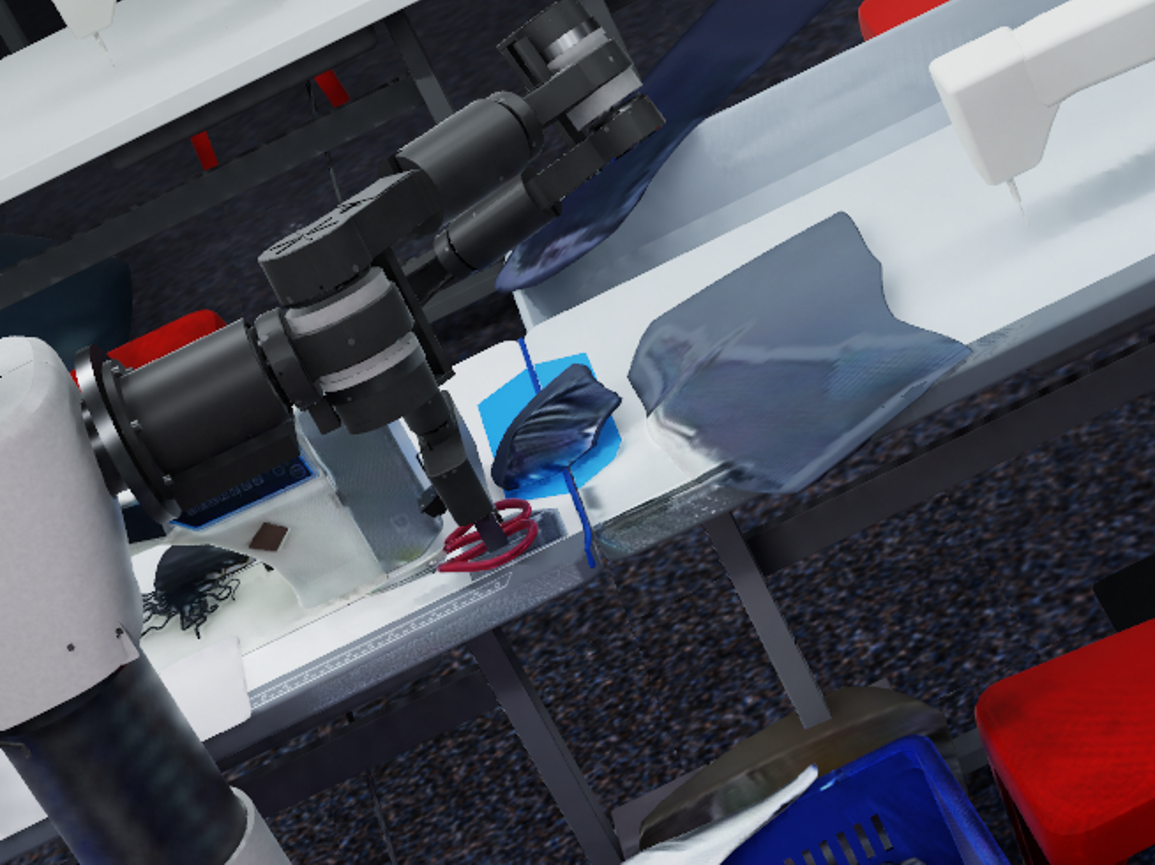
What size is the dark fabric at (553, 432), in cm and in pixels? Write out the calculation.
Real size: about 16.1 cm
Edge pixels: (500, 486), (602, 384)
Size in the image = sqrt((602 - 500)^2 + (486 - 384)^2) = 144 px
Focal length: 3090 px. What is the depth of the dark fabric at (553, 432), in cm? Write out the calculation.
Depth = focal length * real size / size in the image = 3090 * 16.1 / 144 = 345.5 cm
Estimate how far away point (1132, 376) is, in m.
3.690
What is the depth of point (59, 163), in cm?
487.7
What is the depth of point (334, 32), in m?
4.874
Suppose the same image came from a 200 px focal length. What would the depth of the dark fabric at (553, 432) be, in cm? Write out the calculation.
Depth = focal length * real size / size in the image = 200 * 16.1 / 144 = 22.4 cm
